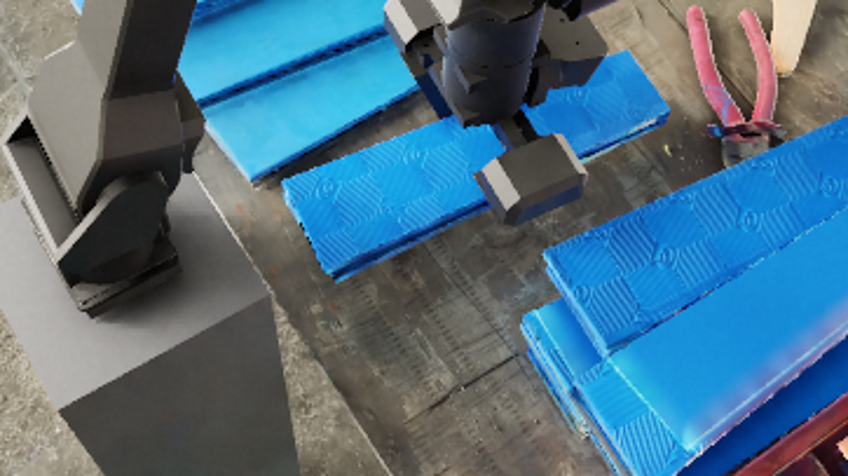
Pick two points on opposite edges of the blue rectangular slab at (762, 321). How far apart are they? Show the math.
Physical size ~ 7.3 cm
Endpoints: (730, 281), (803, 372)
Size in the image = sqrt((803 - 730)**2 + (372 - 281)**2) = 117 px
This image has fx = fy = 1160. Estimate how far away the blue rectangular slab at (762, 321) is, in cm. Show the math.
Distance = focal length * physical size / size in the image = 1160 * 7.3 / 117 = 72.4 cm
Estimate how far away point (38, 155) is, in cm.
62.7
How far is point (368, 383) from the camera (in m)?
0.828
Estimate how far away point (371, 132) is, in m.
0.918
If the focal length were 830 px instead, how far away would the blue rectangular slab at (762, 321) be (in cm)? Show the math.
Distance = focal length * physical size / size in the image = 830 * 7.3 / 117 = 51.8 cm
